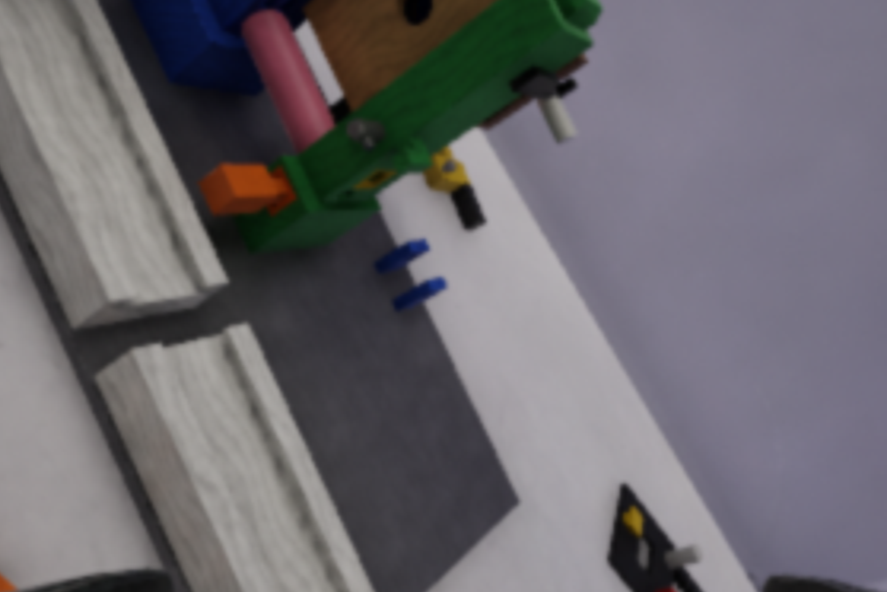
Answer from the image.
<question>Relative to my gripper, is the pink cylinder at <265, 39> on the left or the right?</question>
<answer>left</answer>
<question>Distance the end effector must still advance to draw level with the pink cylinder at <265, 39>?</question>
<answer>11.9 inches</answer>
<question>Which way, and how far, should the hand shift sideways to be centered on the green post at <513, 49>?</question>
<answer>right: 0.3 inches</answer>
<question>How far to go forward till I'm level with the green post at <513, 49>?</question>
<answer>9.4 inches</answer>
